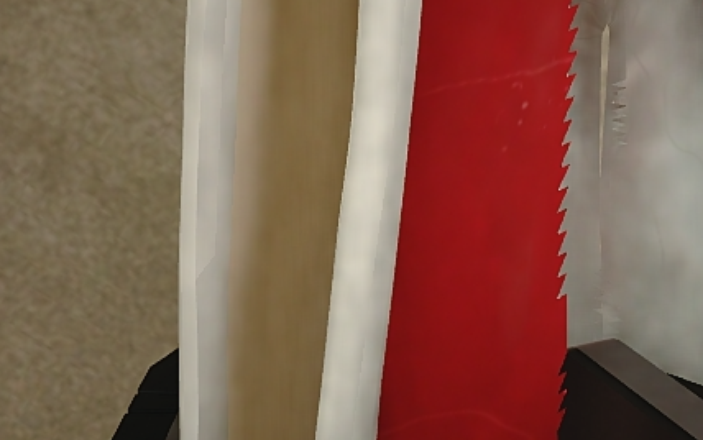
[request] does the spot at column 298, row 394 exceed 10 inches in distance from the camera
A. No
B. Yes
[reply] A. No
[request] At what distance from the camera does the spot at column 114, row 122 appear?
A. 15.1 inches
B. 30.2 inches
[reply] A. 15.1 inches
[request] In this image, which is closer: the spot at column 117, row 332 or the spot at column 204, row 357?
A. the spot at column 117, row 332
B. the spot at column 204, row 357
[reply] B. the spot at column 204, row 357
